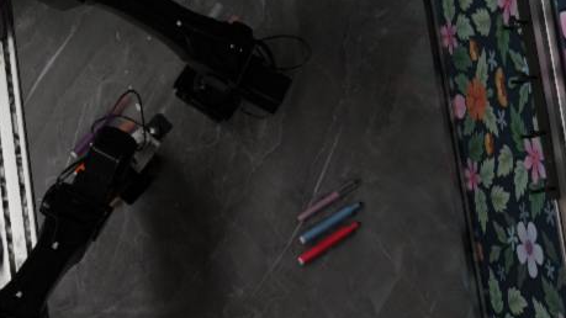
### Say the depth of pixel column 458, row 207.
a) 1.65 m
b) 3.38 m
a) 1.65 m

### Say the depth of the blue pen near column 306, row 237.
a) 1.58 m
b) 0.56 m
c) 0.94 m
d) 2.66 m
a) 1.58 m

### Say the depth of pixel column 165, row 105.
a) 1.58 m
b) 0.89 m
a) 1.58 m

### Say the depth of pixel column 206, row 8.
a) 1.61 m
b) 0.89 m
a) 1.61 m

